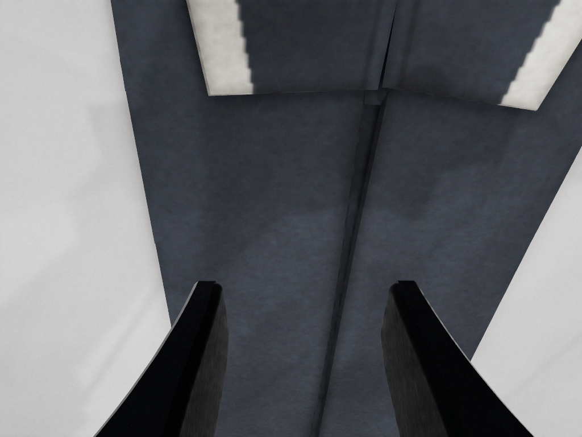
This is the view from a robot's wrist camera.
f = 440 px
How far off is the spot at (556,27) from whoever took this picture?
=> The photo places the spot at (556,27) at a depth of 0.136 m.
Give the range difference of the spot at (497,83) relative to the spot at (154,409).
=> The camera's distance to the spot at (497,83) is greater than its distance to the spot at (154,409) by 0.072 m.
Depth of the spot at (291,159) from the viewer?
=> The distance from the camera to the spot at (291,159) is 0.165 m.
